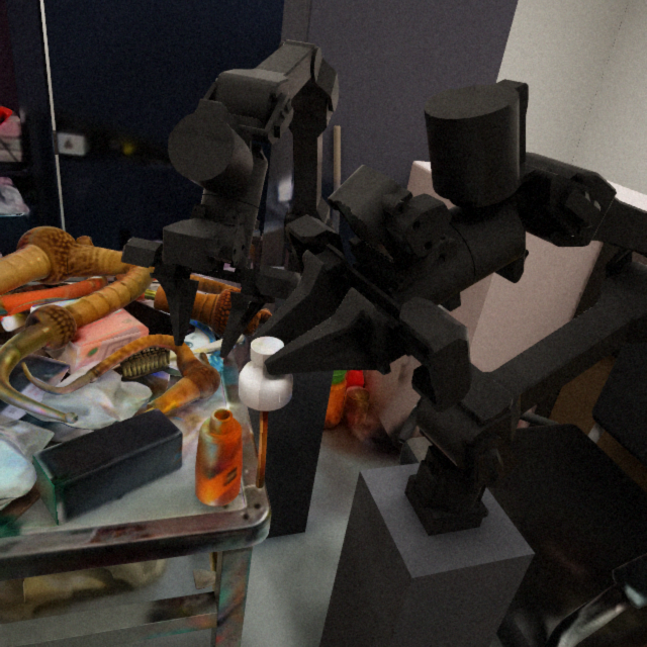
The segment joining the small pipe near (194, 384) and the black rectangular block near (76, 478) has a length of 19.6 centimeters.
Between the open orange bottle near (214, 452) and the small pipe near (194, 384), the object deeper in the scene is the small pipe.
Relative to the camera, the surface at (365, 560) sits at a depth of 60.3 centimeters.
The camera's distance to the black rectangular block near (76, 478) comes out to 48.5 centimeters.
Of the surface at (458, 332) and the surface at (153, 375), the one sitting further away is the surface at (153, 375).
